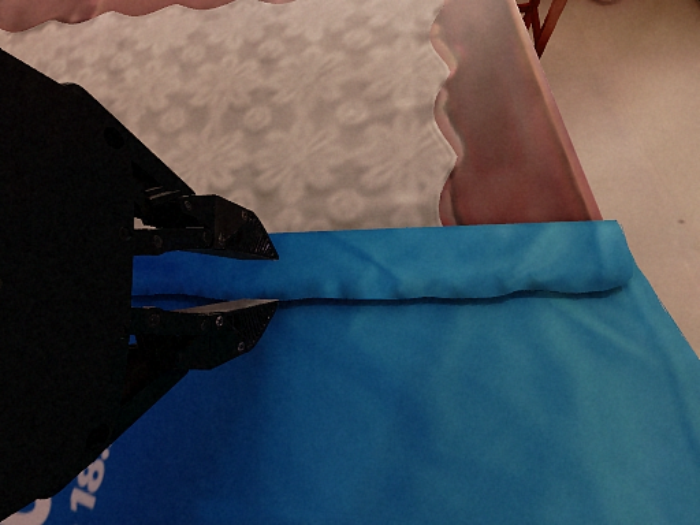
As far as I can tell, point (643, 414) is 16cm from the camera.
The actual distance between point (406, 347) and point (491, 464) is close to 8cm.
From the lens, point (301, 237) is about 22cm away.
The camera depth at point (107, 289) is 6cm.
The distance from the camera to point (587, 402) comes out to 16cm.
The distance separating point (557, 338) and point (107, 289) is roughly 22cm.
Measured from the camera, point (406, 347) is 19cm away.
